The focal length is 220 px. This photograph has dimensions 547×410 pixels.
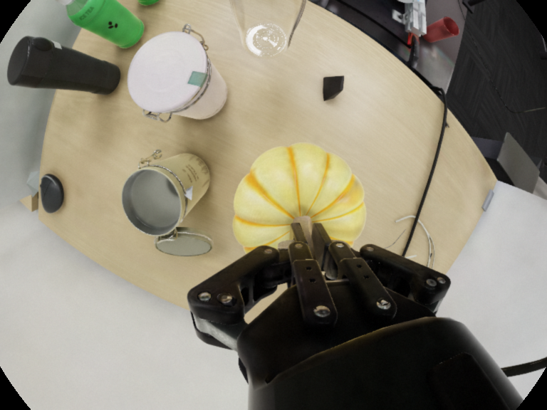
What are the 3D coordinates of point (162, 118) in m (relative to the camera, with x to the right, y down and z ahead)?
(-0.198, -0.155, 0.337)

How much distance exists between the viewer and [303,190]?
0.172 m

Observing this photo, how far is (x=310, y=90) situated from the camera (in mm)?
340

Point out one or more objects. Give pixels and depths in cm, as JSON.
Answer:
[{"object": "beige canister", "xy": [157, 198], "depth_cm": 31.9}, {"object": "white canister", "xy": [157, 82], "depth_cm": 17.6}, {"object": "black cable", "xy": [415, 221], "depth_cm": 42.8}, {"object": "green bottle", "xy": [122, 23], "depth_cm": 20.4}, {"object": "red cup", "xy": [437, 34], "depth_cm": 31.9}]

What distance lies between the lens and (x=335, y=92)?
31.3 centimetres

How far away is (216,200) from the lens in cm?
39.3

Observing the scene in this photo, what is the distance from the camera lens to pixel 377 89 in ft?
1.126

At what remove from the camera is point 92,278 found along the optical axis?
1.332 feet

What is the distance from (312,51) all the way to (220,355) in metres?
0.678

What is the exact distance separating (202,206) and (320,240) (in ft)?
0.981

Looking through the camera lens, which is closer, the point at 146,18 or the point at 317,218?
the point at 317,218

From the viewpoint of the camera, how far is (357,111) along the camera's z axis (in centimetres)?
35.6

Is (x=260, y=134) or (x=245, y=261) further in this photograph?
(x=260, y=134)

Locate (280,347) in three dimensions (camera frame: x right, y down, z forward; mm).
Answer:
(2, 46, 60)

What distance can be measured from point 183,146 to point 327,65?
0.967 feet

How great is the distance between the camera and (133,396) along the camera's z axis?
0.768ft

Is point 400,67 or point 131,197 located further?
point 400,67

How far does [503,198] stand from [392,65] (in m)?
0.523
